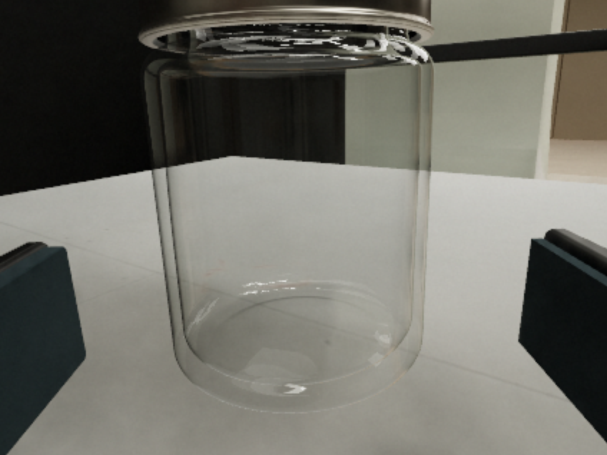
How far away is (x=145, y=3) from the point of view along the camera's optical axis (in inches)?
3.61

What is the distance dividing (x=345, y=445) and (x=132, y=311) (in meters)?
0.097

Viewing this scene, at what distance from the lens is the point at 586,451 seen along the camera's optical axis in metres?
0.090

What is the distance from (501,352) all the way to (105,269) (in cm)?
16.5

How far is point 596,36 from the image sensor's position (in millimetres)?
833

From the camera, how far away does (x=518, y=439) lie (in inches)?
3.68

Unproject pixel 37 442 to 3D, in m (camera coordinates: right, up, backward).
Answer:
(-0.059, -0.048, -0.099)

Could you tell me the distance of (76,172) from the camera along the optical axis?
1.098 metres

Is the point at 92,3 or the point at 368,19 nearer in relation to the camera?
the point at 368,19

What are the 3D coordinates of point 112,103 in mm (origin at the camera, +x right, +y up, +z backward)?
(-487, 317, -1116)

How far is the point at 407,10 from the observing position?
8.7cm

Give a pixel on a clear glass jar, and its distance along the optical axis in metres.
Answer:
(314, 236), 0.089 metres

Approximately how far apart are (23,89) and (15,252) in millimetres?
1102

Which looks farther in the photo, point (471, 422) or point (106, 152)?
point (106, 152)

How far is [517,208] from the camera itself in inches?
10.93

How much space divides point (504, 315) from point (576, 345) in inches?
3.53

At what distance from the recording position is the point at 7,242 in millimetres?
242

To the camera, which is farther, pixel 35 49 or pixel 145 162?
pixel 145 162
